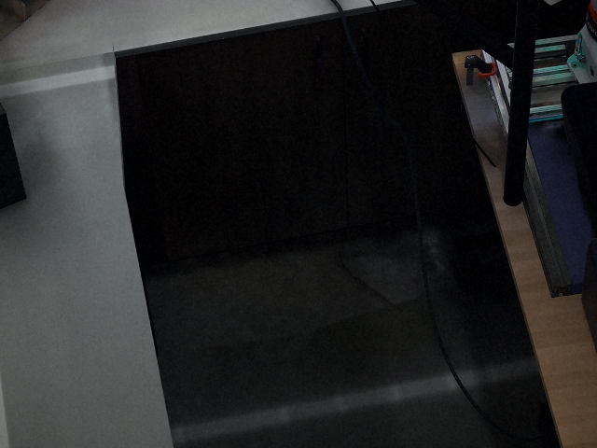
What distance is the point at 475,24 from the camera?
3510mm

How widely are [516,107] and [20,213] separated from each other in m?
0.969

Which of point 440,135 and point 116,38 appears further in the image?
point 440,135

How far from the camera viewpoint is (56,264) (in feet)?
11.778

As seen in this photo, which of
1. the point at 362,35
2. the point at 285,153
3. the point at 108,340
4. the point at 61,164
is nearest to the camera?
the point at 108,340

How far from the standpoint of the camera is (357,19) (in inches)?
158.09

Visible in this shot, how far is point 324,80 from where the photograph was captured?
4.145 m

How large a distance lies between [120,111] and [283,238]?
0.640 metres

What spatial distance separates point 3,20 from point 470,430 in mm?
1394

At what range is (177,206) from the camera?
4.379 meters

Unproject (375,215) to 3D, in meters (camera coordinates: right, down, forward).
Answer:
(0.184, -0.021, 4.555)

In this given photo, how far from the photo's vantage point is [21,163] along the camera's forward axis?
12.289ft

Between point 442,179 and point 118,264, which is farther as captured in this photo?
point 442,179

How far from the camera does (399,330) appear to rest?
4507 millimetres

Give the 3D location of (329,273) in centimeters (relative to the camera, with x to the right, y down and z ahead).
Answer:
(7.6, 12.1, 461.8)

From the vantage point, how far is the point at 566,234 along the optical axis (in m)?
3.660

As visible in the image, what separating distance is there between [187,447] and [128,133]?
73.8cm
